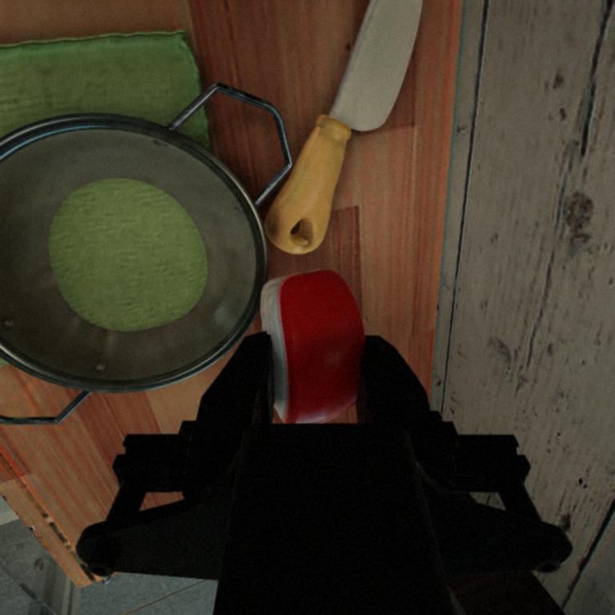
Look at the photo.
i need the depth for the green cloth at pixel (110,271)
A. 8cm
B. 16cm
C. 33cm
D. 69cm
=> B.
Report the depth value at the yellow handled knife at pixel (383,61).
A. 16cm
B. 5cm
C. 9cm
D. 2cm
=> A.
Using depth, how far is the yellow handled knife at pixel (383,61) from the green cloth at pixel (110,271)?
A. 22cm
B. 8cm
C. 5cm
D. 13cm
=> D.
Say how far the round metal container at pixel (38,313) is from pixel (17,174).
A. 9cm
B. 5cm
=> B.
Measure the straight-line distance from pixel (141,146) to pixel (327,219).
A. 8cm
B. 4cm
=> A.
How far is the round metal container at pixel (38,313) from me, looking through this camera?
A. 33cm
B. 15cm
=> B.
